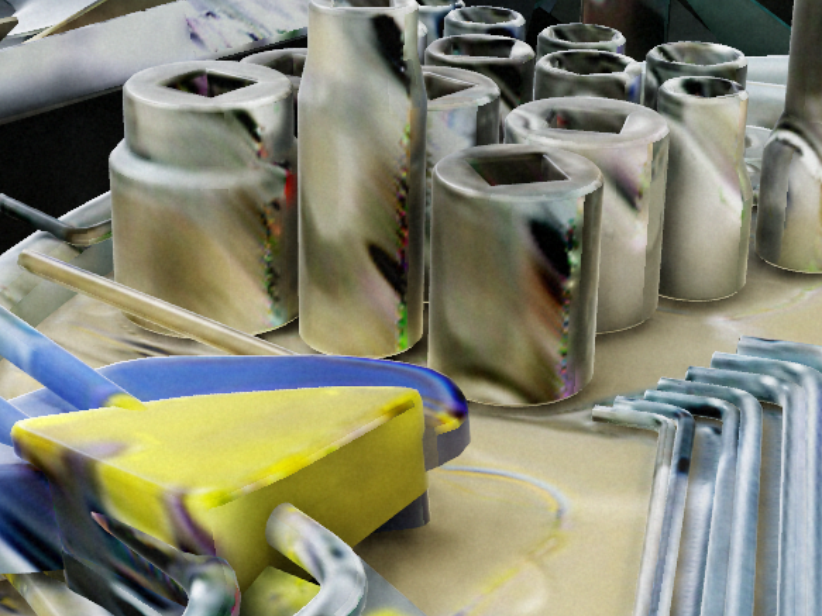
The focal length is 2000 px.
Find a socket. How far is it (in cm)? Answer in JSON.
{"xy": [494, 320], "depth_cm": 32.8}
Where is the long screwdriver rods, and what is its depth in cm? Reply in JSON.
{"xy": [0, 330], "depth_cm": 28.2}
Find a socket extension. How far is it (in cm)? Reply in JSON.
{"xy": [805, 162], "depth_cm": 38.5}
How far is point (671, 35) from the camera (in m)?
1.340
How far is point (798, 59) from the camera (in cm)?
38.3
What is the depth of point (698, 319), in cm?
37.4
